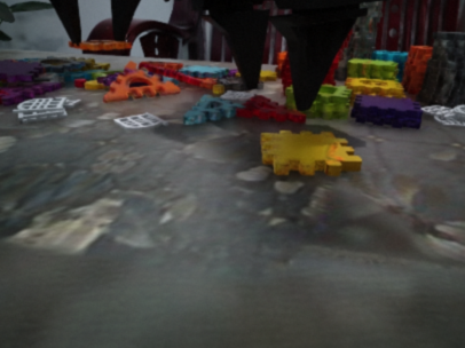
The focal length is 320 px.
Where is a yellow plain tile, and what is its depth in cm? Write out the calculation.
Location: (310, 148)
Opposite edges: (261, 152), (353, 154)
Span in the image = √((353 - 261)² + (154 - 152)²) = 92 px
Physical span ≈ 5.4 cm
Distance from the camera = focal length × physical span / span in the image = 320 × 5.4 / 92 = 18.8 cm
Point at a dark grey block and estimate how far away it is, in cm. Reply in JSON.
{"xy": [455, 57], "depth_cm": 29.8}
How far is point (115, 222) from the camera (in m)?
0.128
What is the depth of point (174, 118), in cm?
25.8
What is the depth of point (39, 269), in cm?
10.4
